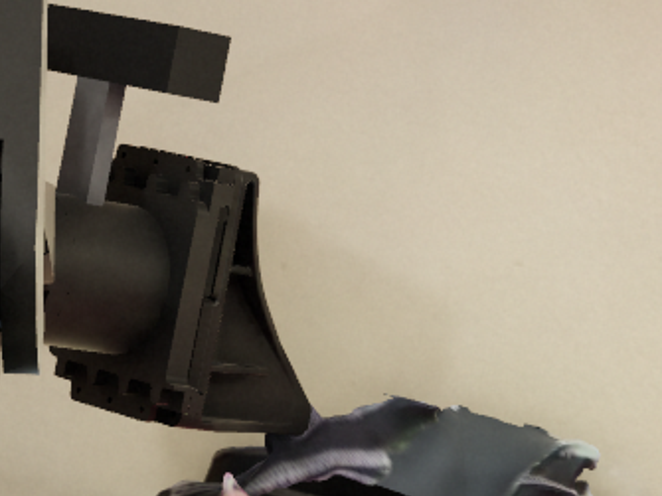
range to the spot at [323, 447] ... 1.44 m
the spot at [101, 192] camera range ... 1.37 m
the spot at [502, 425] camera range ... 1.48 m
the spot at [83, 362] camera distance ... 1.40 m
